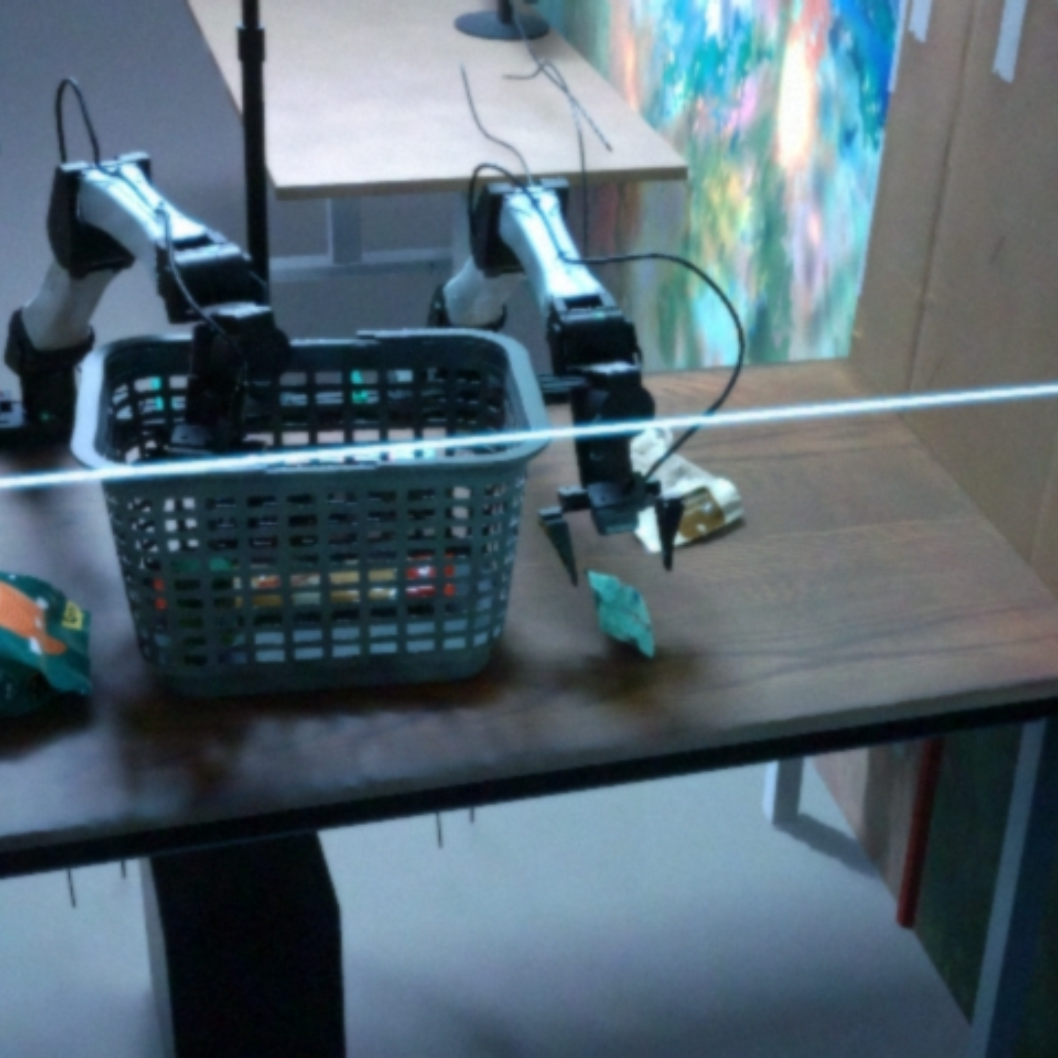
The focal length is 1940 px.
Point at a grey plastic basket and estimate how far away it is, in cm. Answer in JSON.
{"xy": [366, 638], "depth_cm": 190.7}
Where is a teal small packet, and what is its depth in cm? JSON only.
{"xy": [613, 613], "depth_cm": 202.3}
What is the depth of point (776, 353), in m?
3.151
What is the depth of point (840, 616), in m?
2.152
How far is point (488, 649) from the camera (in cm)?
197.0
